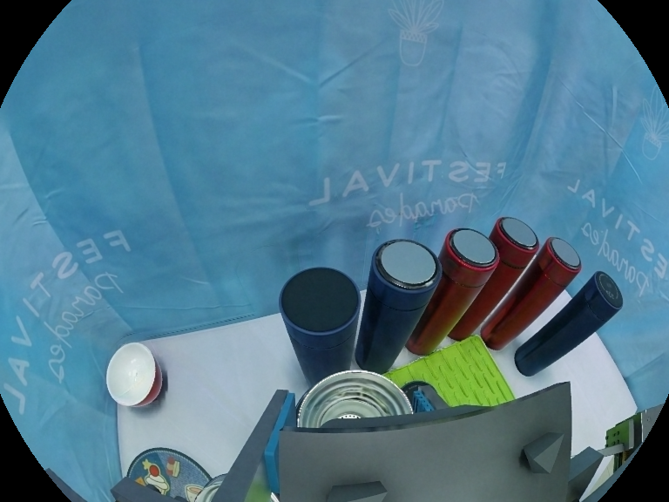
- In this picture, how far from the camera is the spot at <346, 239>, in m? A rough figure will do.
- 0.38 m
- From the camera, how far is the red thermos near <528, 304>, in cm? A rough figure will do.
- 27 cm
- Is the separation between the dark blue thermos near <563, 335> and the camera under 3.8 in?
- no
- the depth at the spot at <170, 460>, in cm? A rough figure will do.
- 22 cm
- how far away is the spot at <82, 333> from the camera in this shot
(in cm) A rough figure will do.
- 24 cm
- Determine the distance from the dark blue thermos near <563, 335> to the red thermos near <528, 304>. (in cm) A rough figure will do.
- 8 cm
